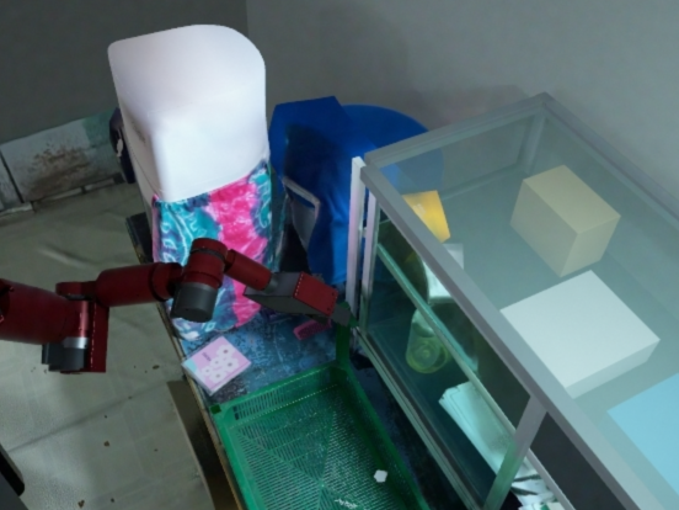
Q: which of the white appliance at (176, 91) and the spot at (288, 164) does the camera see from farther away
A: the spot at (288, 164)
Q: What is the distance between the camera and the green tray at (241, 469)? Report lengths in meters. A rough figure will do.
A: 1.3 metres
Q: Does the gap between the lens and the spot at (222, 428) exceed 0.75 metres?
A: yep
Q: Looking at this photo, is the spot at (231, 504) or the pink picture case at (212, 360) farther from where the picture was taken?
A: the spot at (231, 504)
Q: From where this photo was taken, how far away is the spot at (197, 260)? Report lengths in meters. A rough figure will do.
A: 1.0 metres
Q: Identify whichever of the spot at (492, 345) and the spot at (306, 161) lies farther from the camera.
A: the spot at (306, 161)
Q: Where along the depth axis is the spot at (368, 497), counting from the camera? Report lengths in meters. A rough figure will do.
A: 1.3 metres
